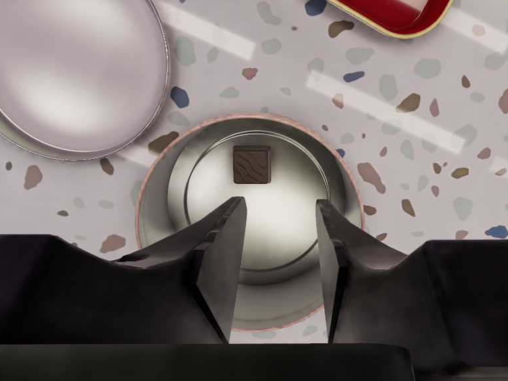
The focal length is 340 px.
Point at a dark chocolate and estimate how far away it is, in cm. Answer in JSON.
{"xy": [259, 165], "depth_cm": 23.3}
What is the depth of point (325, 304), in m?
0.124
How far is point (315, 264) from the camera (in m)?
0.267
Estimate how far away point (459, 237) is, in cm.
27.3
